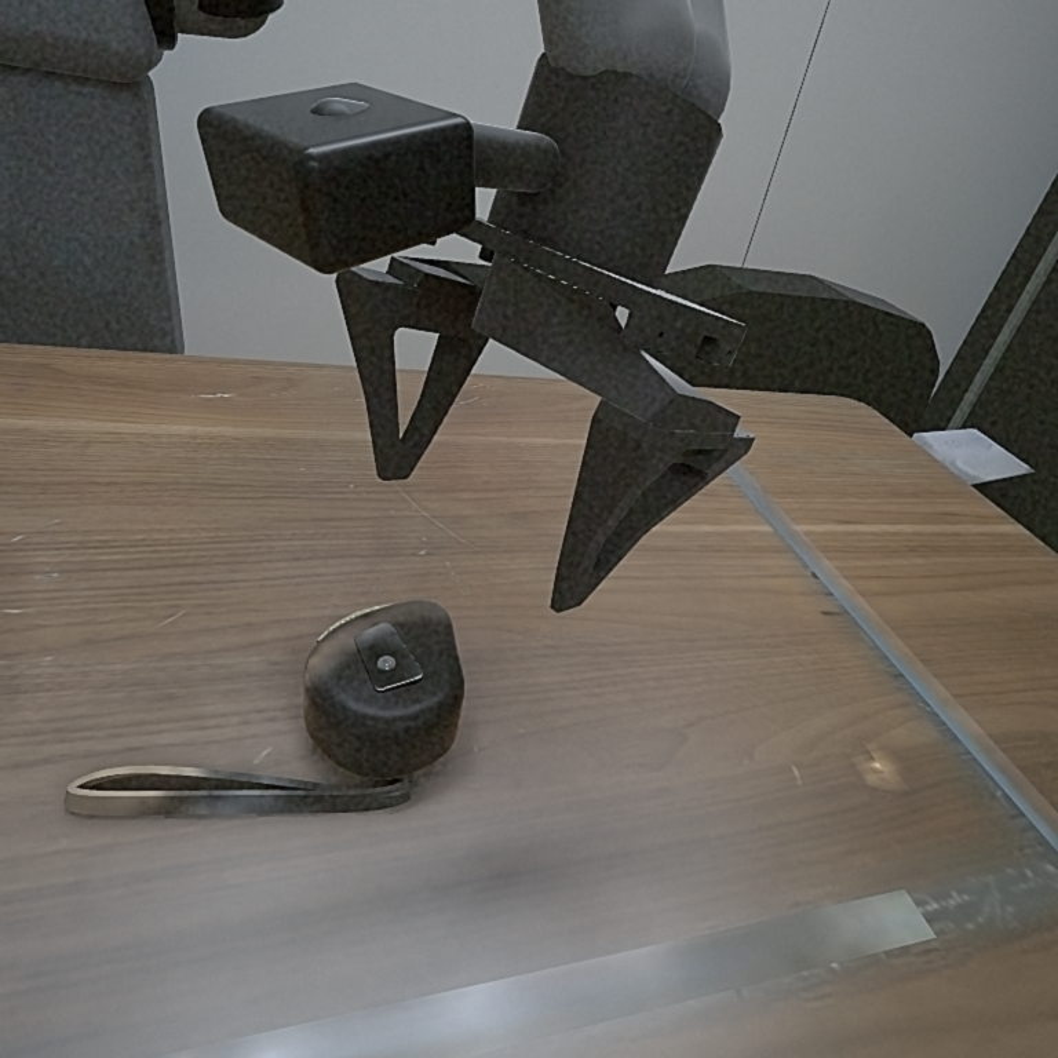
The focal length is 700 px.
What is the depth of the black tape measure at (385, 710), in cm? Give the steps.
True size ~ 6.9 cm
Endpoints: (366, 609), (399, 778)
Apparent size = sqrt((399 - 366)**2 + (778 - 609)**2) = 172 px
Depth = focal length * true size / apparent size = 700 * 6.9 / 172 = 28.1 cm
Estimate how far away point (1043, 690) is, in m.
0.386
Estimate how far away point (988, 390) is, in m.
1.780
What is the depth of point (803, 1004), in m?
0.233
